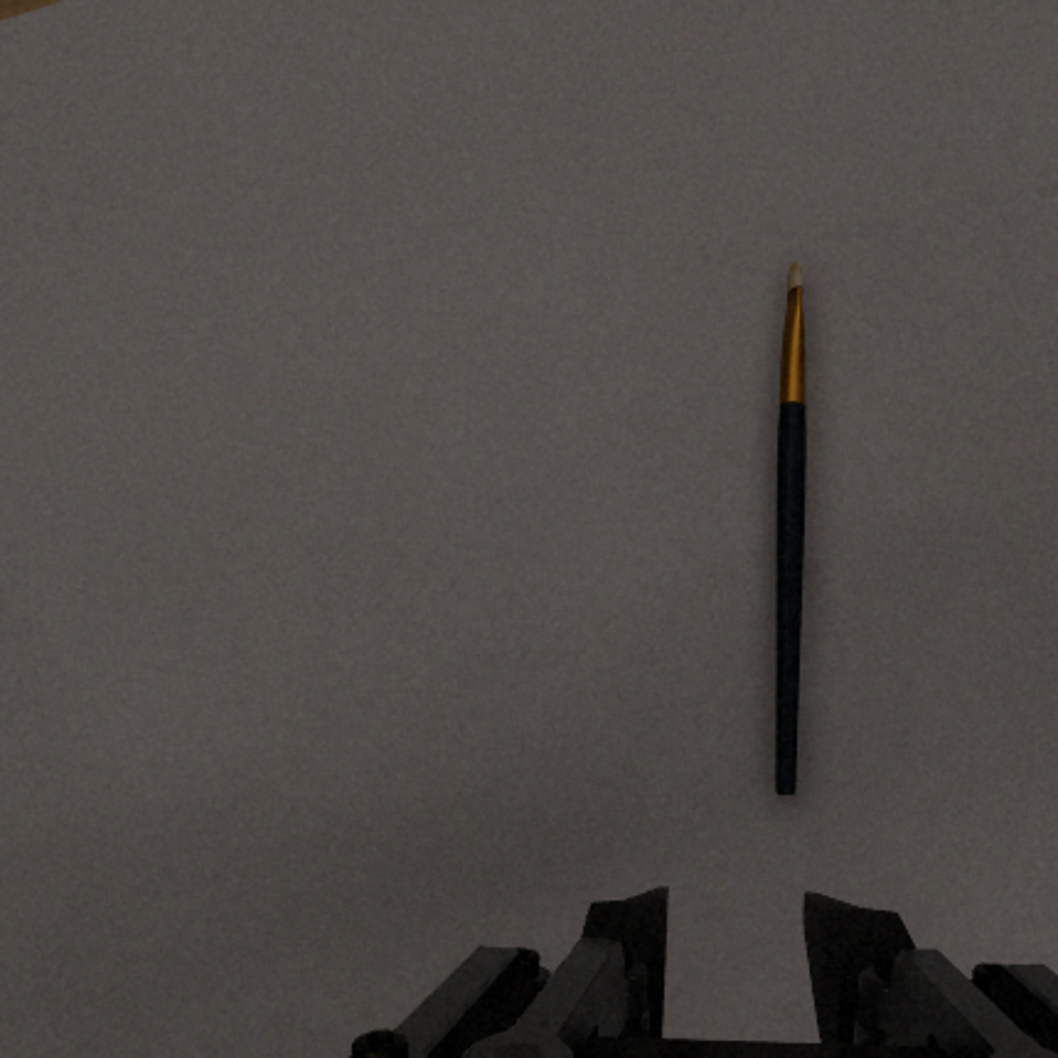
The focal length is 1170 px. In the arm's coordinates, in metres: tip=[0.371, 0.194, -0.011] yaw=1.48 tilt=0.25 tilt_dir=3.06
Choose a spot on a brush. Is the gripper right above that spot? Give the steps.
Brush: pixel (793, 365)
Going straight down, the gripper lands at: (724, 889)
Offset right in the image: about 0.016 m
Offset up in the image: about 0.143 m
Image right, in the arm's axes = (cos(yaw), sin(yaw)) = (cos(1.48), sin(1.48)) = (0.091, 0.996)
Image up, in the arm's axes = (-sin(yaw), cos(yaw)) = (-0.996, 0.091)
Move = offset right * image right + offset up * image up = 0.016 * (0.091, 0.996) + 0.143 * (-0.996, 0.091) = (-0.141, 0.029) m
Goal = tip + move = (0.371, 0.194) + (-0.141, 0.029) = (0.230, 0.223) m
Length of the move = sqrt((-0.141)^2 + 0.029^2) = 0.144 m
Lined up (within 0.02 m)? 0.144 >= 0.02, so no
